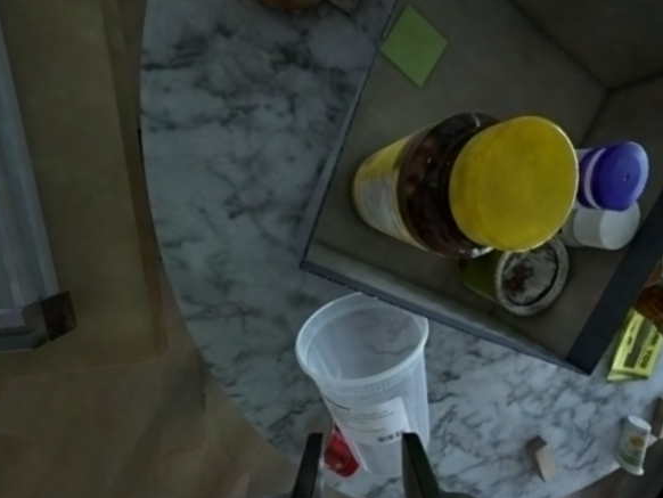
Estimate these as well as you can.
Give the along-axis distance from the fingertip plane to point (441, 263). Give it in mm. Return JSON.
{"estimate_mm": 176}
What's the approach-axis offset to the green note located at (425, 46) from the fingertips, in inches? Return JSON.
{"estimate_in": 4.0}
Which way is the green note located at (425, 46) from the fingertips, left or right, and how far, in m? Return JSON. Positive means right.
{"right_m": 0.063}
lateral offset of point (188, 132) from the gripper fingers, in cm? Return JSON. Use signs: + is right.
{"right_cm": -14.4}
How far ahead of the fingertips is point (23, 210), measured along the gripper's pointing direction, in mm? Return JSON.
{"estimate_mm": 87}
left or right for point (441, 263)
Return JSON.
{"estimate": "right"}
